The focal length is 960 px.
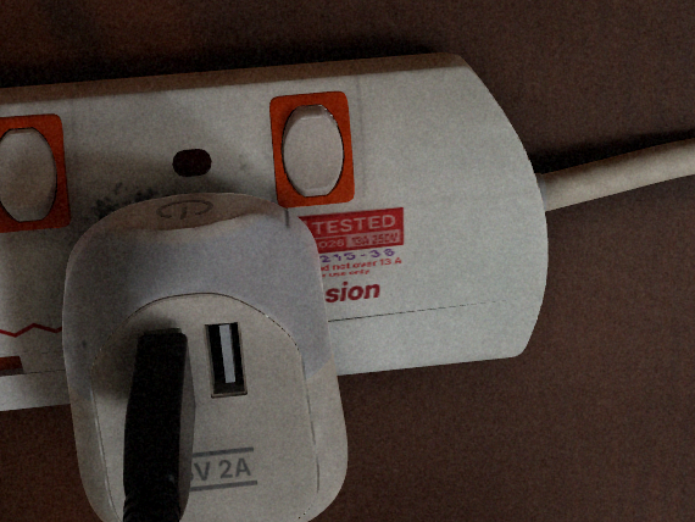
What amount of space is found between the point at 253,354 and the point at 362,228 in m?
0.041

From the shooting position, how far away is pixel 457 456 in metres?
0.249

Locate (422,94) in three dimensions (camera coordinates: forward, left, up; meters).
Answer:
(0.184, -0.014, 0.032)

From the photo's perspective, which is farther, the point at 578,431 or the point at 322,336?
the point at 578,431

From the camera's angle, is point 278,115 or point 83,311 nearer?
point 83,311

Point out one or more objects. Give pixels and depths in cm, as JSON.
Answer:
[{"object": "black plug", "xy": [149, 501], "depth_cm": 12.8}]

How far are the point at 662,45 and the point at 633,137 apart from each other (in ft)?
0.069

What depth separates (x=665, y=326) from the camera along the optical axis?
0.240 m

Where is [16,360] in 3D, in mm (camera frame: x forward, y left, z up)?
(196, 68, -20)

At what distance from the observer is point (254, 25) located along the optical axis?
7.71 inches

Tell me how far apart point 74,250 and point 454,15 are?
0.092 meters

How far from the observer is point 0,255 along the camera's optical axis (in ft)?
0.595

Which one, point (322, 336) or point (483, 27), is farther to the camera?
point (483, 27)

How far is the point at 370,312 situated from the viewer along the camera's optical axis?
7.79 inches

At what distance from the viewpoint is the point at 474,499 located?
256 mm

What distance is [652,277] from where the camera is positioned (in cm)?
23.3

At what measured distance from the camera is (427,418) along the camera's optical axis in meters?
0.243
